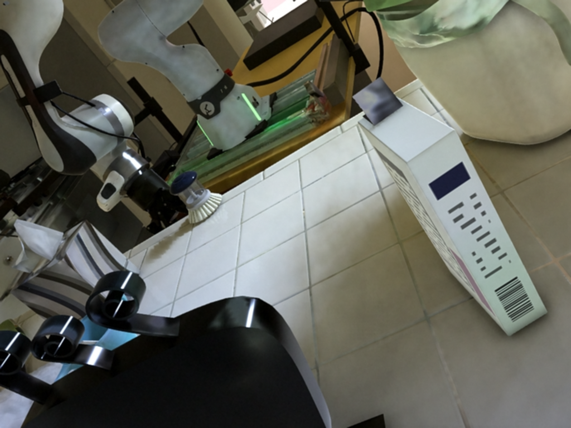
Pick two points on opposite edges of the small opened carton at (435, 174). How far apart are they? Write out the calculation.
True size ≈ 21.1 cm
Edge pixels: (376, 78), (528, 324)
Size in the image = √((528 - 376)² + (324 - 78)²) = 289 px
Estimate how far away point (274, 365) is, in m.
0.27
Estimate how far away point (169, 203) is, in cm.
98.8
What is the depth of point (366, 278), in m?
0.51
